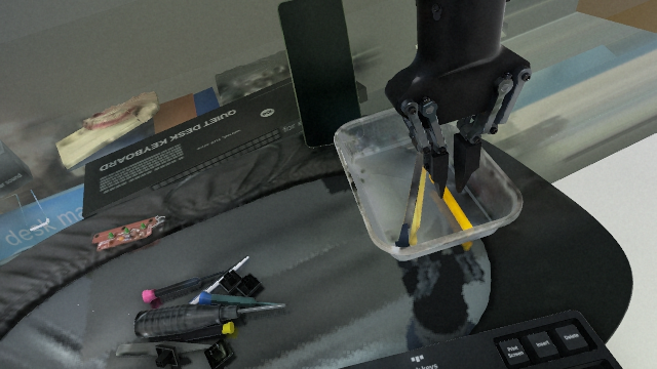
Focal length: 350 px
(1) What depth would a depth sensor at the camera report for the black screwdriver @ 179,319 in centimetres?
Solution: ~27.3 centimetres
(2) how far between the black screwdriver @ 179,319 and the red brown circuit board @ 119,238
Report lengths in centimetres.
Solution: ~14.8 centimetres
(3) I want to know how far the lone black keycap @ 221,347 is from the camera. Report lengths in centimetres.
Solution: ~26.8 centimetres
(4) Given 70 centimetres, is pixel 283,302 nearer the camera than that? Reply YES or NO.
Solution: YES
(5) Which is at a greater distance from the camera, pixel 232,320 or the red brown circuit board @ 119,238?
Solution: The red brown circuit board @ 119,238
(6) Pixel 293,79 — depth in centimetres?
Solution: ~39.2 centimetres
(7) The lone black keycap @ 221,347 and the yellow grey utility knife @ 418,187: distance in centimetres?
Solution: ~22.0 centimetres
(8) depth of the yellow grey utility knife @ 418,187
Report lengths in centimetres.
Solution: ~33.3 centimetres
